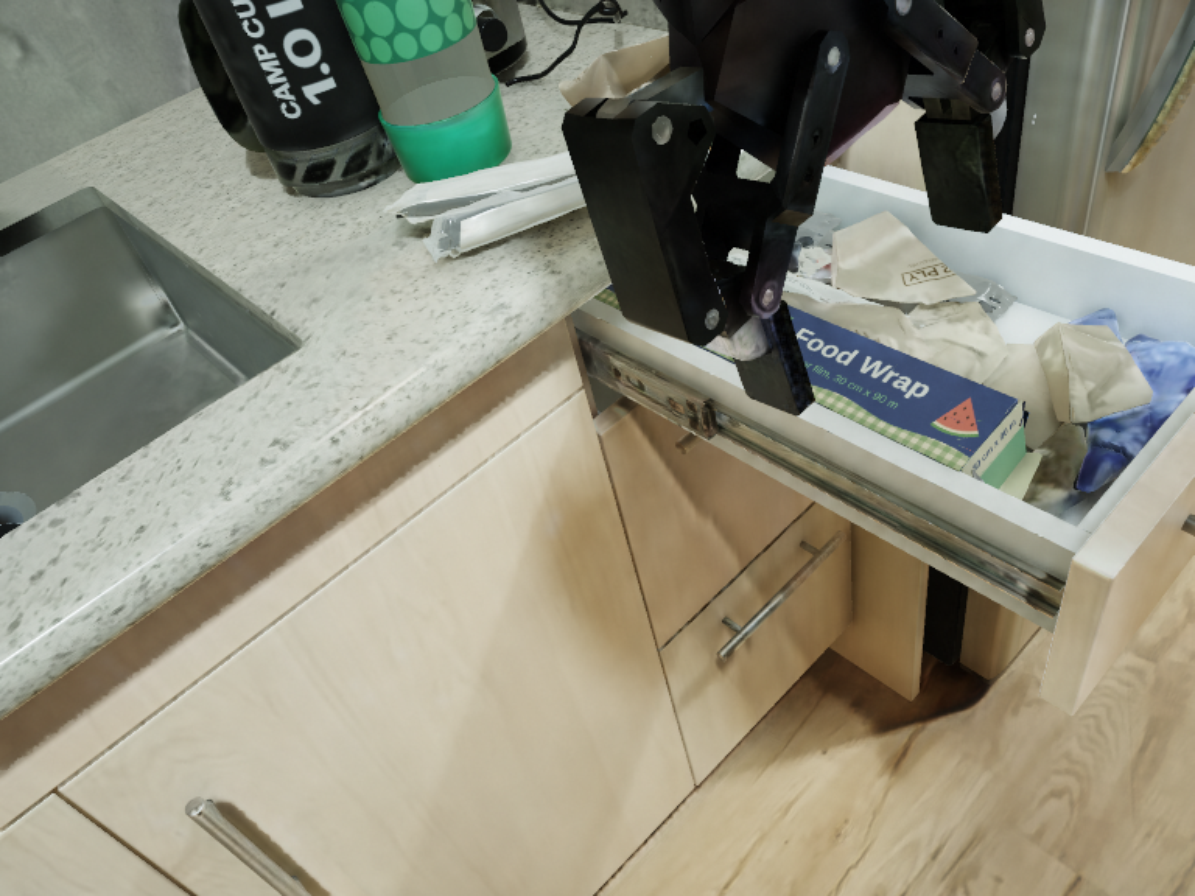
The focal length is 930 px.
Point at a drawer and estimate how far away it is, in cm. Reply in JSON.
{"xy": [789, 585], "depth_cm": 97.4}
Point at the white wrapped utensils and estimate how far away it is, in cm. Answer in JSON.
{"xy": [545, 173], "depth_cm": 60.4}
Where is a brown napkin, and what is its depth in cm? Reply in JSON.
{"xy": [890, 274], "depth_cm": 68.1}
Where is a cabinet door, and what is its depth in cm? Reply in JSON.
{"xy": [528, 716], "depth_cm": 79.9}
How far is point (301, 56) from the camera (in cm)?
62.5
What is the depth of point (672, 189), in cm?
20.5
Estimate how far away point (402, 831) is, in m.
0.746
